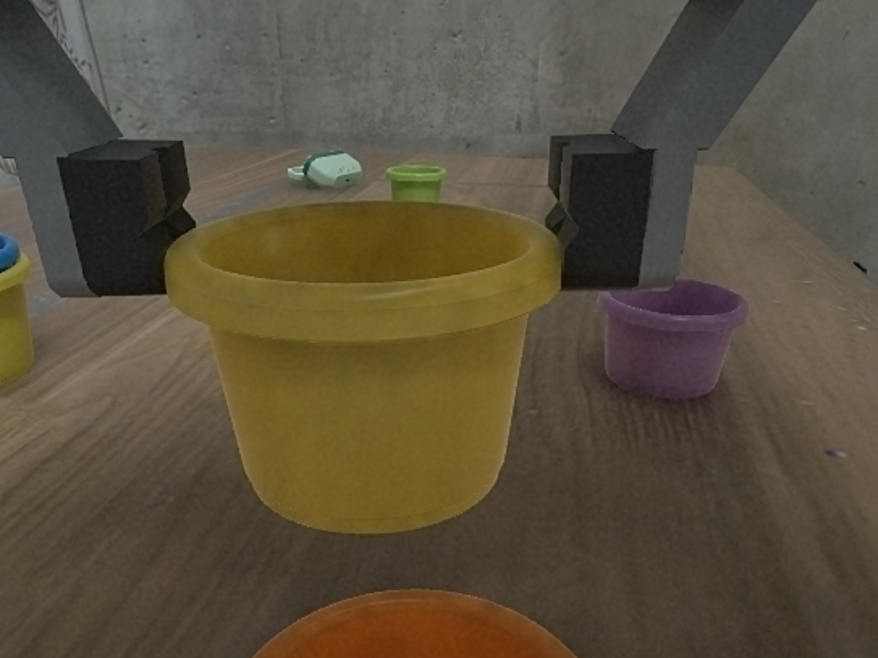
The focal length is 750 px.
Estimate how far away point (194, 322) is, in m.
0.38
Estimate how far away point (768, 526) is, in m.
0.22
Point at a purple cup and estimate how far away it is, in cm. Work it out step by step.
Location: (657, 359)
Endpoints: (605, 348), (732, 332)
Span in pixels = √((732 - 605)² + (348 - 332)²) = 128 px
Real span ≈ 5.0 cm
Distance from the camera = focal length · real span / span in pixels = 750 · 5.0 / 128 = 29.3 cm
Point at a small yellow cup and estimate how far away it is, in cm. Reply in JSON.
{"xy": [400, 426], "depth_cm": 9.0}
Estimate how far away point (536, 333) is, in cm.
37.1
